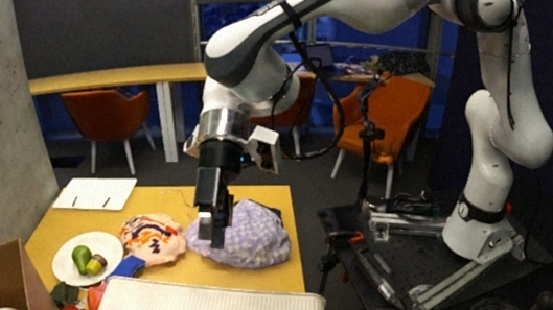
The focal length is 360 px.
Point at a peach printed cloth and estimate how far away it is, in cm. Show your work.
Location: (145, 234)
Endpoints: (125, 248), (182, 229)
Size in pixels = √((182 - 125)² + (248 - 229)²) = 60 px
Real size ≈ 18.3 cm
Depth = focal length × real size / size in pixels = 360 × 18.3 / 60 = 109.8 cm
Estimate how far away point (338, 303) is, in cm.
172.1
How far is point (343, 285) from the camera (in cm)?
181.8
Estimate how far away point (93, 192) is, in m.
1.304
